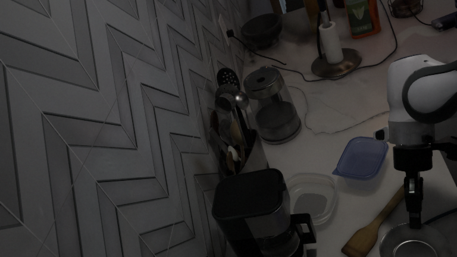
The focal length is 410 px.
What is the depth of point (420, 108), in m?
0.713
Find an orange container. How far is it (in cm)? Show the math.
Location: (360, 21)
Edges: (347, 20), (378, 14)
Apparent span = sqrt((378 - 347)^2 + (20 - 14)^2) = 32 px
Actual span: about 12.7 cm
Distance from the camera = focal length * actual span / apparent span = 410 * 12.7 / 32 = 162.7 cm
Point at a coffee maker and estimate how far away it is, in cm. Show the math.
Location: (248, 198)
Edges: (216, 222), (290, 207)
Apparent span = sqrt((290 - 216)^2 + (222 - 207)^2) = 76 px
Actual span: about 17.6 cm
Distance from the camera = focal length * actual span / apparent span = 410 * 17.6 / 76 = 94.9 cm
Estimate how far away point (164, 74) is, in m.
1.053
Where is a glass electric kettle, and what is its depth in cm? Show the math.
Location: (276, 113)
Edges: (258, 69), (283, 138)
Apparent span = sqrt((283 - 258)^2 + (138 - 69)^2) = 73 px
Actual span: about 25.2 cm
Distance from the camera = focal length * actual span / apparent span = 410 * 25.2 / 73 = 141.5 cm
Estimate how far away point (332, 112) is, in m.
1.481
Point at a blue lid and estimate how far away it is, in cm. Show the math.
Location: (365, 157)
Edges: (343, 151), (380, 167)
Apparent span = sqrt((380 - 343)^2 + (167 - 151)^2) = 40 px
Actual span: about 12.0 cm
Distance from the camera = focal length * actual span / apparent span = 410 * 12.0 / 40 = 123.0 cm
